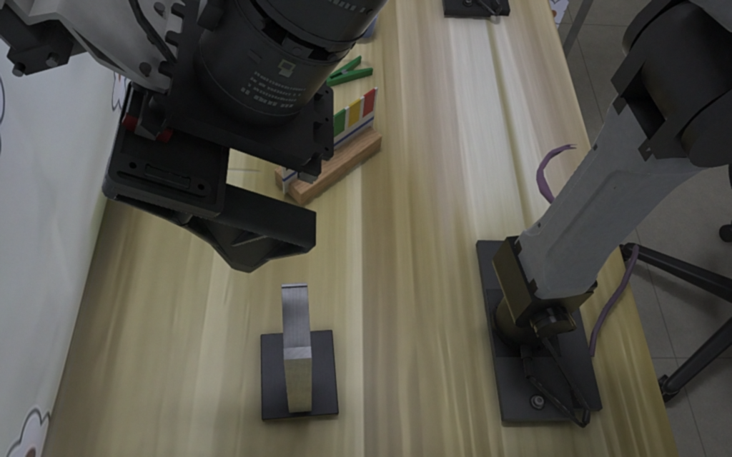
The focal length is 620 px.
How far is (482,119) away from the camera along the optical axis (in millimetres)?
851

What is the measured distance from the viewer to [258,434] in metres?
0.606

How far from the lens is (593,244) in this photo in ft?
1.564

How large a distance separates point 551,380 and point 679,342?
1050mm

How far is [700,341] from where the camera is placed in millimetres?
1518

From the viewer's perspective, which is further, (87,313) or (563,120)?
(563,120)

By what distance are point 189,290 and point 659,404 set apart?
520mm

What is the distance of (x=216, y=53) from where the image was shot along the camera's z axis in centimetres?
26.5

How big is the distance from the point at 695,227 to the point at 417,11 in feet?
3.805

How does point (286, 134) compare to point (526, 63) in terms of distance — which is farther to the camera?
point (526, 63)

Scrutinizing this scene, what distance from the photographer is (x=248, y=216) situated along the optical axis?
0.289m

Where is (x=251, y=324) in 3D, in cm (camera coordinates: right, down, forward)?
(-12.3, 10.4, 66.6)

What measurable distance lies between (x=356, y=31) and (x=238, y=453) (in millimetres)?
470

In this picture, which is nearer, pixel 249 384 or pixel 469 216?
pixel 249 384

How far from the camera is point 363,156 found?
0.788 m

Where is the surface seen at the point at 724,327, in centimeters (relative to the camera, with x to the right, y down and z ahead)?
(81.0, 22.4, 139.6)

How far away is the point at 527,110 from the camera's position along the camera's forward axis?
867 mm
